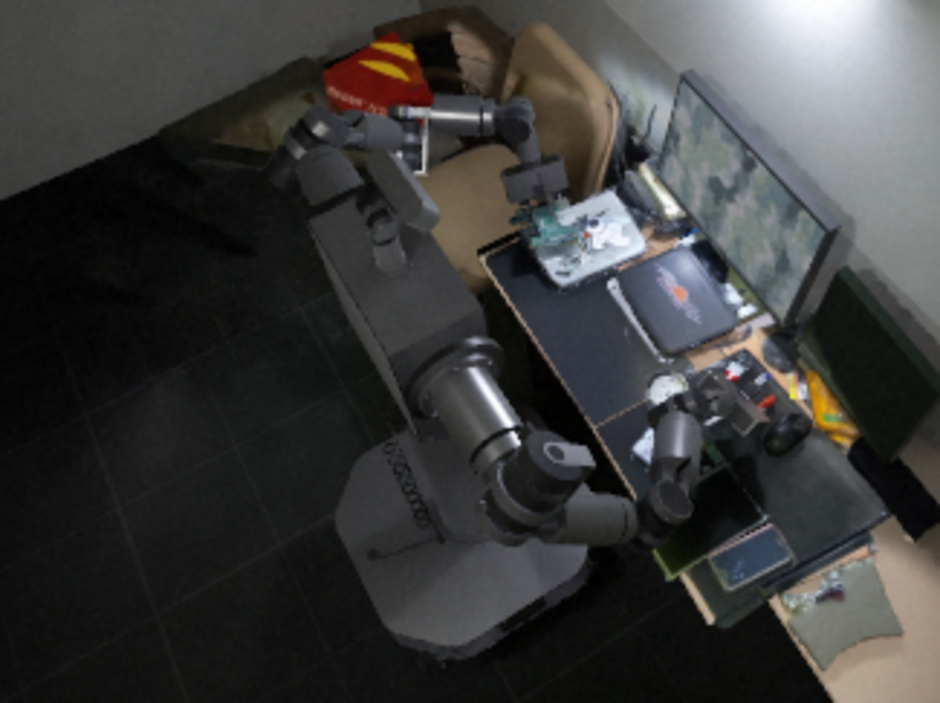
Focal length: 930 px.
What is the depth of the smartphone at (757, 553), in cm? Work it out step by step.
True size ≈ 15.4 cm
Endpoints: (717, 575), (783, 540)
Apparent size = √((783 - 717)² + (575 - 540)²) = 75 px
Depth = focal length × true size / apparent size = 930 × 15.4 / 75 = 191.0 cm
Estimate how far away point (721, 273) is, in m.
2.231
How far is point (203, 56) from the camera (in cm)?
356.0
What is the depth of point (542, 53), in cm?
253.0
